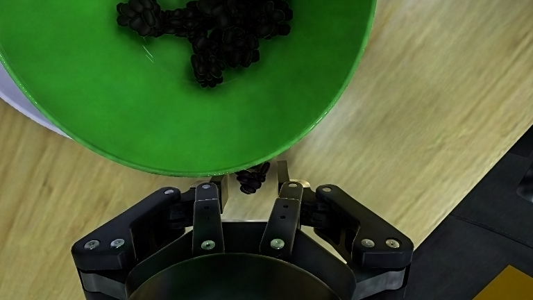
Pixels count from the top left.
### Do we move right or left to line up with pixel (524, 51)?
Should be right.

### left or right of the jaws: pixel (439, 4)
That's right.

### Relative move from jaws to pixel (457, 186)?
15.3 cm right, 1.3 cm down and 0.7 cm forward in the hand's frame.

